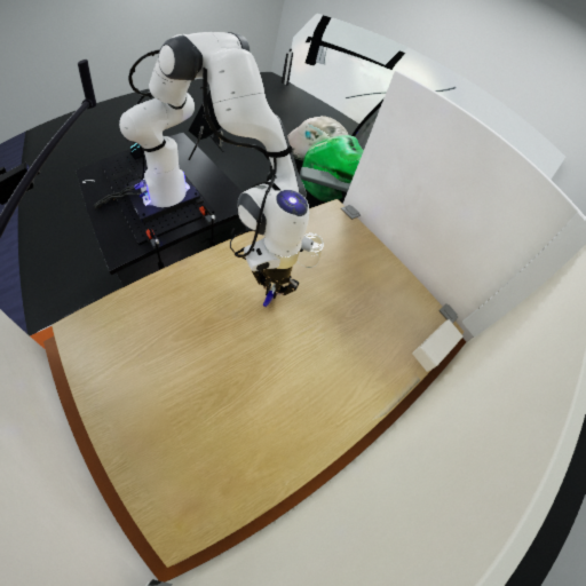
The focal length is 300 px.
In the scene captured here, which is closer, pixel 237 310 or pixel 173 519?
pixel 173 519

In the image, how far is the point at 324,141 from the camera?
140.7 centimetres

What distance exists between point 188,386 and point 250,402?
0.162 metres

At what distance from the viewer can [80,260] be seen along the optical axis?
1650 millimetres

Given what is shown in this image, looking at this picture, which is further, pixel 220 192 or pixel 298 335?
pixel 220 192

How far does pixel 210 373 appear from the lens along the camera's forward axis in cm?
73.6

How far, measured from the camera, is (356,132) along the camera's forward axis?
1572 millimetres

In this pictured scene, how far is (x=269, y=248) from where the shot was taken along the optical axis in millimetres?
676

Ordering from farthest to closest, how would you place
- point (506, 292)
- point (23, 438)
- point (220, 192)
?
point (220, 192), point (506, 292), point (23, 438)

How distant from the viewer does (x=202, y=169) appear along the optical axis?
1192mm

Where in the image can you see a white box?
[442,341]

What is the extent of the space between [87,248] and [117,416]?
1574 mm

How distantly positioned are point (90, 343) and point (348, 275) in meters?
0.832

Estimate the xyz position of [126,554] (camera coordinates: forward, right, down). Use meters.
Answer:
(0.428, -0.384, 0.602)

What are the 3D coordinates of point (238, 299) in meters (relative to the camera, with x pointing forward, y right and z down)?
(0.871, -0.159, 0.018)

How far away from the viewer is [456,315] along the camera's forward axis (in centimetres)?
98.0

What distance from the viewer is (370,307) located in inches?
37.13

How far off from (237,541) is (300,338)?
0.584m
